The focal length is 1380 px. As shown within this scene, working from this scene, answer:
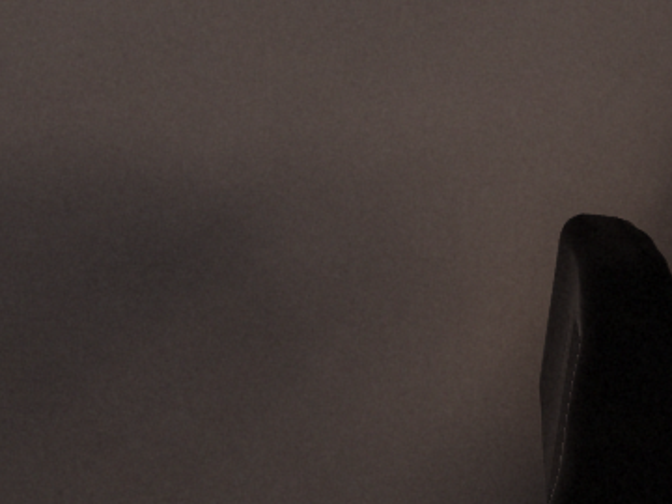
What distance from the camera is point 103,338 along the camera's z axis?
0.570ft

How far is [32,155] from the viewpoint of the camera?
17.2cm

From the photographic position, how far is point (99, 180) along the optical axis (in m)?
0.174

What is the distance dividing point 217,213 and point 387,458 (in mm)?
38

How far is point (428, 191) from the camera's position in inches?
7.12

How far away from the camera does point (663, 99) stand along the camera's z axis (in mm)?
186

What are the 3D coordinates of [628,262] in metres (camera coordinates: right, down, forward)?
(0.023, 0.001, 0.109)

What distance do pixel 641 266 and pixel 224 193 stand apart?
7.8 centimetres

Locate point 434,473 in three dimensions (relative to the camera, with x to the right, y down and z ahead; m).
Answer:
(0.012, 0.028, 0.181)

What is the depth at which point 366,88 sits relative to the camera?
0.179m

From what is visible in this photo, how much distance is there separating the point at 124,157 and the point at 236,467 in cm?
4.2

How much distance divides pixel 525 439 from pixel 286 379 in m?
0.032

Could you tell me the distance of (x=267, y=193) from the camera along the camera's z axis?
0.177m

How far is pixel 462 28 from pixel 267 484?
0.210 ft

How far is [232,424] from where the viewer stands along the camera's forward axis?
0.176 meters

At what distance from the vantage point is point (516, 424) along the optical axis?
183mm

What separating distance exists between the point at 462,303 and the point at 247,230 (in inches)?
1.17

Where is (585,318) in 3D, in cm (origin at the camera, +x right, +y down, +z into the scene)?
(1.8, 0.5, 10.2)
